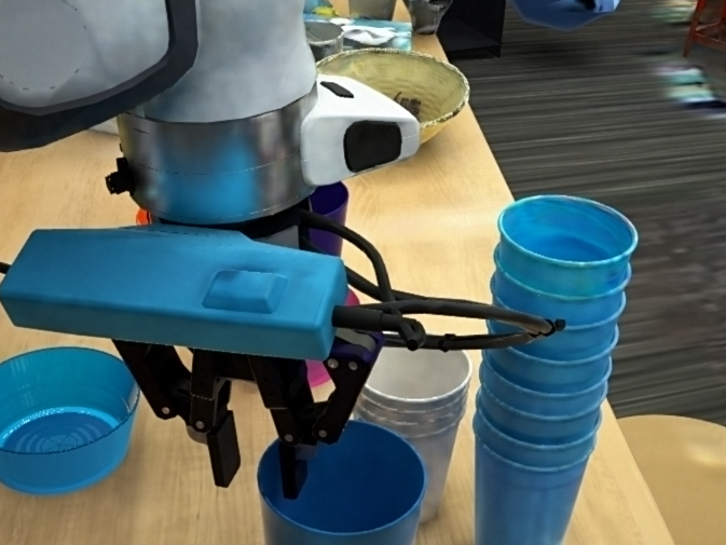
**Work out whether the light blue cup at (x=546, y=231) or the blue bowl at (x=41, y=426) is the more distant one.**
The blue bowl.

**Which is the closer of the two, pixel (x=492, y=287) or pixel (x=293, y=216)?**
Pixel (x=293, y=216).

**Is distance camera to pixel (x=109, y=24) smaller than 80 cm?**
Yes.

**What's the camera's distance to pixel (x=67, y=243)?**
43.1 cm.

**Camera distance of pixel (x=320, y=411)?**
53.3 cm.

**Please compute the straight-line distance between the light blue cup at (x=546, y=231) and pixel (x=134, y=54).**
30.6 cm.

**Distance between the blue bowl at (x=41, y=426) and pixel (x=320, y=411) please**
34.6 cm.

